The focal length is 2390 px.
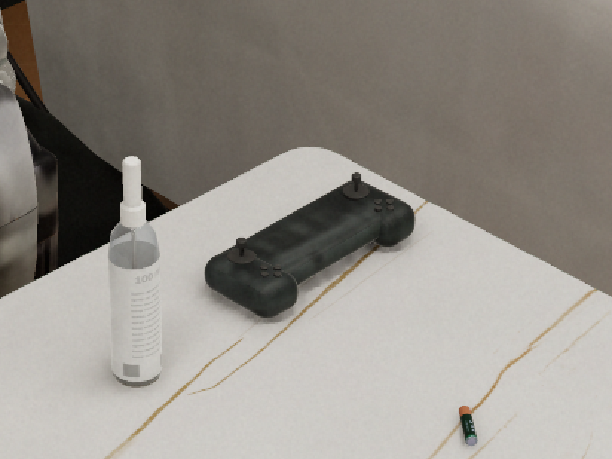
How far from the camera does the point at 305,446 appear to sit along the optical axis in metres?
2.009

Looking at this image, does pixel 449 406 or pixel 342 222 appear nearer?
pixel 449 406

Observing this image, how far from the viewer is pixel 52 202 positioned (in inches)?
95.93

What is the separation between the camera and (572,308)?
85.86 inches

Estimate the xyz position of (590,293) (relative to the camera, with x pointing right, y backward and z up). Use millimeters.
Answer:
(263, -2201, -59)

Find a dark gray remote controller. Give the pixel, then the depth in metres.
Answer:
(257,271), 2.156 metres

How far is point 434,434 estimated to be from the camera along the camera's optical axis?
2024mm

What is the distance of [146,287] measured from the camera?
2.014 meters

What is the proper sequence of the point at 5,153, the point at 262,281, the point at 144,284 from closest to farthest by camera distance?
the point at 144,284
the point at 262,281
the point at 5,153

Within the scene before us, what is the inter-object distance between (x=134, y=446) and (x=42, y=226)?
48.8 centimetres

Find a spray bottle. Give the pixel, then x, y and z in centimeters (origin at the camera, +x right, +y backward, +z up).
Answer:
[138,280], at (-14.0, -200.7, -4.2)

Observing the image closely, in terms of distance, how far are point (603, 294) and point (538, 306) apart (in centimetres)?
6.5

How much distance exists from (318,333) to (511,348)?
0.173 metres

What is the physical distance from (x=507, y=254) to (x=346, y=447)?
330 mm

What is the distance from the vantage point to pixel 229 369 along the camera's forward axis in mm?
2096

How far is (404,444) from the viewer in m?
2.012

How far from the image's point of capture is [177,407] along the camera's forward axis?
2050 millimetres

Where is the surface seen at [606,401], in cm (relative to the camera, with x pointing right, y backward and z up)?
(26.0, -206.6, -14.9)

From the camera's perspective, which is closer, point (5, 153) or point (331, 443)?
point (331, 443)
